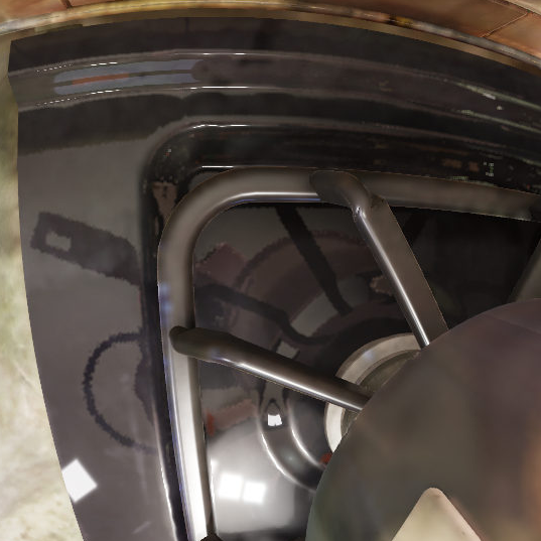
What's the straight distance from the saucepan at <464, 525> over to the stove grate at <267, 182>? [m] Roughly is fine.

0.13

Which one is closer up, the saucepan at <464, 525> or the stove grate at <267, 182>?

saucepan

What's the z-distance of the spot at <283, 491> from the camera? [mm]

216

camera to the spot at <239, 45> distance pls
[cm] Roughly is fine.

16

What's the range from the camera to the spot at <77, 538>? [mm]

192

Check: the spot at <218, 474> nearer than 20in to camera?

yes

